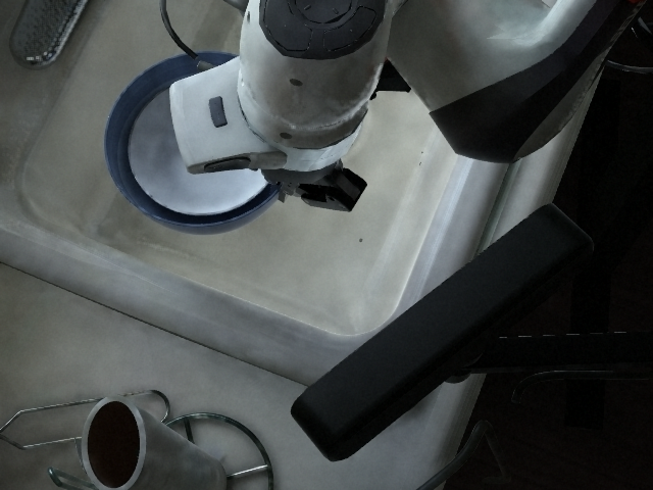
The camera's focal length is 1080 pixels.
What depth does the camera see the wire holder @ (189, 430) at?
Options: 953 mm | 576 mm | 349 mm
953 mm
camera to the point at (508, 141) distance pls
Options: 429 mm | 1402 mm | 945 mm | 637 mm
637 mm
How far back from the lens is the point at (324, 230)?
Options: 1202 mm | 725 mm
1202 mm
